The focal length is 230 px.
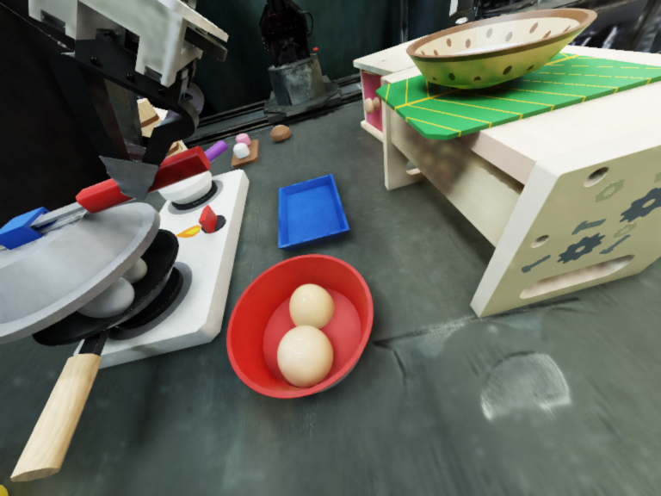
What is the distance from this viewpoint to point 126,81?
0.108 metres

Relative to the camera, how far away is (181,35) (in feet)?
0.270

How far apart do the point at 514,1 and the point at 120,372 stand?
96.3 centimetres

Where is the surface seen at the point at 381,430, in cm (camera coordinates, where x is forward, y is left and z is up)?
(15.0, -3.3, -11.7)

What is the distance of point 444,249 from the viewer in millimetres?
234

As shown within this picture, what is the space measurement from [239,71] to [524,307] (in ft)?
2.897

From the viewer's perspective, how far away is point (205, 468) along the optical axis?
0.513ft

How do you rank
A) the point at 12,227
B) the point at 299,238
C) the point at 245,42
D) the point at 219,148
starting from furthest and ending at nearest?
the point at 245,42 → the point at 219,148 → the point at 299,238 → the point at 12,227

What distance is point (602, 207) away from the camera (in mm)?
111

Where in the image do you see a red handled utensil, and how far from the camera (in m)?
(95, 200), 0.161 m

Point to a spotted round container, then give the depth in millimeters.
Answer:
(460, 58), 126 millimeters

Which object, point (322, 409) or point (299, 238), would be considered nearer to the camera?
point (322, 409)

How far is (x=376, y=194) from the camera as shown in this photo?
1.045ft

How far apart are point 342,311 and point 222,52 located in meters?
0.193

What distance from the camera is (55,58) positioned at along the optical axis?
0.099m

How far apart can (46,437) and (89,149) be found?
1.903 ft

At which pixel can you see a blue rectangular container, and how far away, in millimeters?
(299, 212), 322 millimeters

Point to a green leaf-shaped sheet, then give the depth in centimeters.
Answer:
(441, 109), 14.5 centimeters

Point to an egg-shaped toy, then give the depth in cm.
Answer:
[303, 308], 19.1 cm

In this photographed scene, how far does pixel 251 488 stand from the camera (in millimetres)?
145

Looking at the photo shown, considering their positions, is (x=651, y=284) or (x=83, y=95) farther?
(x=651, y=284)

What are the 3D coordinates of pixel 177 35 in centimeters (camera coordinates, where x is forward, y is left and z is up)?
(7.9, 5.1, 7.1)
